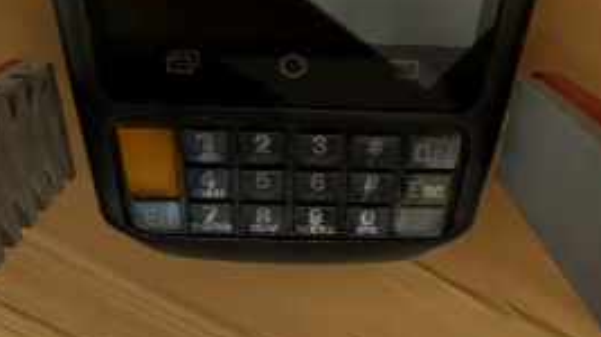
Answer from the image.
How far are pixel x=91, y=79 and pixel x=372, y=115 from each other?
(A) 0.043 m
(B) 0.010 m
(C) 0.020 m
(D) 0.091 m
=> (A)
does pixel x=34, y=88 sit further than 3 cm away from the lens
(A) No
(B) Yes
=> (B)
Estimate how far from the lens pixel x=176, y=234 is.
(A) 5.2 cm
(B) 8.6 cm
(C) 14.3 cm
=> (B)
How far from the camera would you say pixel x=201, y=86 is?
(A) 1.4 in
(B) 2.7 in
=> (B)
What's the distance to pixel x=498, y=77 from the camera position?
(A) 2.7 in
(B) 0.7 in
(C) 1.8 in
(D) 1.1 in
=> (A)
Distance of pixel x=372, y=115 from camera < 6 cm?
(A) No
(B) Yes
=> (A)
